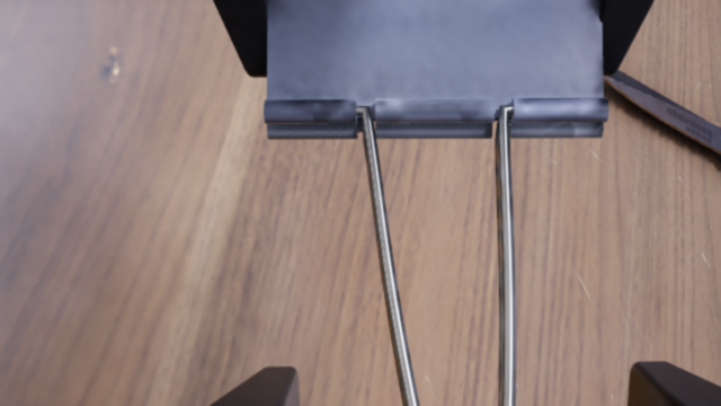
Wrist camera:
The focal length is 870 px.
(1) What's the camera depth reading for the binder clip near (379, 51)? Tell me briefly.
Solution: Roughly 5.2 in from the viewpoint.
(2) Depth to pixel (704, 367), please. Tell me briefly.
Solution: It's 16.3 in away.
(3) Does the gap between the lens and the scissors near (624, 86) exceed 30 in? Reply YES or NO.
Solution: NO
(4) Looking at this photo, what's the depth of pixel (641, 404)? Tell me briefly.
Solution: I'd say 4.0 in.
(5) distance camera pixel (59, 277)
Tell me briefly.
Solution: Roughly 10.6 in.
